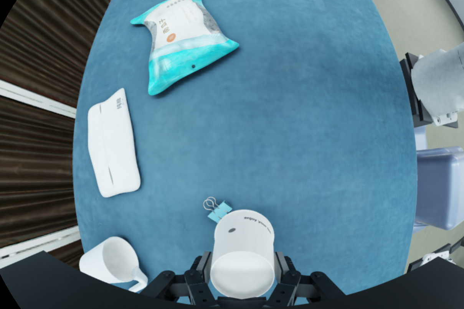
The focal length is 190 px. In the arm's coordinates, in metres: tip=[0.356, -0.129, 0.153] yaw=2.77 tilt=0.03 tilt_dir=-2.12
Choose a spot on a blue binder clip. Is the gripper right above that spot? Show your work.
Blue binder clip: at (217, 212)
Spot straight below the gripper: (243, 226)
Gap right in the picture ≈ -0.039 m
Gap up in the picture ≈ 0.025 m
Picture right, in the arm's axes = (cos(yaw), sin(yaw)) = (cos(2.77), sin(2.77)) = (-0.932, 0.363)
Picture up, in the arm's axes = (-sin(yaw), cos(yaw)) = (-0.363, -0.932)
Move = gap right × picture right + gap up × picture up = -0.039 × (-0.932, 0.363) + 0.025 × (-0.363, -0.932) = (0.027, -0.037) m
Target = tip + move = (0.356, -0.129) + (0.027, -0.037) = (0.383, -0.166) m
Length of the move = √(0.027² + (-0.037)²) = 0.046 m
Lined up (within 0.02 m)? 0.046 ≥ 0.02, so no
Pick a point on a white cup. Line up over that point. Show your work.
White cup: at (121, 255)
Spot straight below the gripper: (243, 226)
Gap right in the picture ≈ -0.229 m
Gap up in the picture ≈ -0.082 m
Picture right, in the arm's axes = (cos(yaw), sin(yaw)) = (cos(2.77), sin(2.77)) = (-0.932, 0.363)
Picture up, in the arm's axes = (-sin(yaw), cos(yaw)) = (-0.363, -0.932)
Move = gap right × picture right + gap up × picture up = -0.229 × (-0.932, 0.363) + (-0.082) × (-0.363, -0.932) = (0.243, -0.007) m
Target = tip + move = (0.356, -0.129) + (0.243, -0.007) = (0.599, -0.136) m
Length of the move = √(0.243² + (-0.007)²) = 0.243 m
Already lined up (within 0.02 m)? 0.243 ≥ 0.02, so no
